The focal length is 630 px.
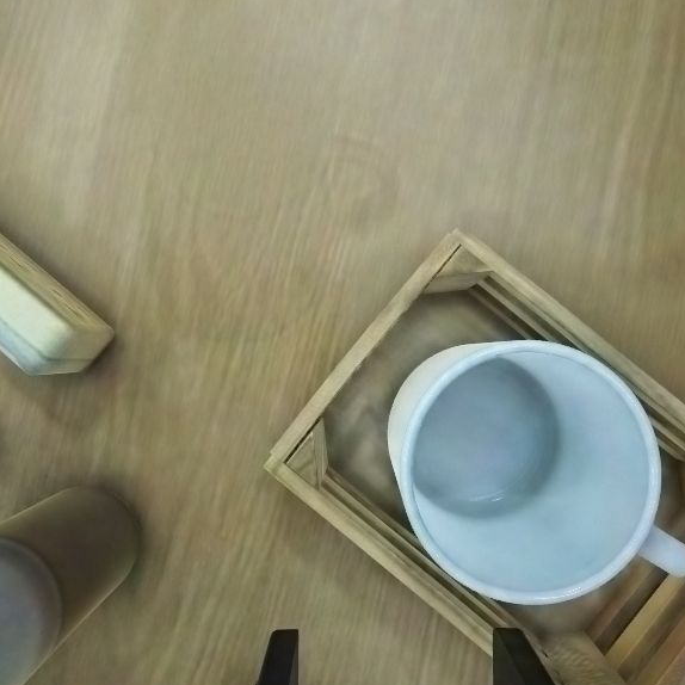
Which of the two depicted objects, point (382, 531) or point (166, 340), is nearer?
point (382, 531)

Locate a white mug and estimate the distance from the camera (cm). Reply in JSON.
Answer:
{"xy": [519, 438], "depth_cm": 27.1}

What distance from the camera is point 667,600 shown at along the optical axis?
244mm

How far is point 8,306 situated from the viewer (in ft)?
0.763

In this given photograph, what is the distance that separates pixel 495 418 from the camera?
0.271 m

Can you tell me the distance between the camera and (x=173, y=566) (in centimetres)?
28.2

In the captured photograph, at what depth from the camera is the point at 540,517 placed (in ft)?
0.802

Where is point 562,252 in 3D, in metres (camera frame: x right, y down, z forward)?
(0.099, -0.041, 0.282)

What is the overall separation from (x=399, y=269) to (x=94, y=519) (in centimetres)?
16.3

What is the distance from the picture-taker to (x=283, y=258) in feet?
0.927

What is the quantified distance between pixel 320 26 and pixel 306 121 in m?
0.044

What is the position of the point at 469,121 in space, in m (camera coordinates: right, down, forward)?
(0.058, -0.101, 0.282)

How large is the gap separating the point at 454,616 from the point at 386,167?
0.185 meters

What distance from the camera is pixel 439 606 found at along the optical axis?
221mm

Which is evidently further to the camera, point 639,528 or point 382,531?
point 382,531

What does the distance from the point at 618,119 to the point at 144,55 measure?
0.715ft

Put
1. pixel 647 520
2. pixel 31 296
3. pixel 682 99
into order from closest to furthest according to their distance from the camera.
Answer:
1. pixel 647 520
2. pixel 31 296
3. pixel 682 99

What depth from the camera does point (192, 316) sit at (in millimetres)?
283
